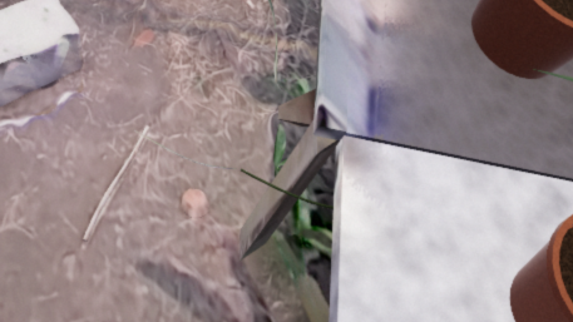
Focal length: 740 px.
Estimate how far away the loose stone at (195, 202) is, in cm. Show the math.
True size ≈ 4.9 cm
Edges: (195, 189), (195, 218)
Apparent size = 218 - 189 = 29 px
Distance = focal length · true size / apparent size = 740 · 4.9 / 29 = 125.0 cm
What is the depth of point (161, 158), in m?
1.25
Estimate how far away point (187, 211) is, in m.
1.22
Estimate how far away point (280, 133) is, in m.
1.27
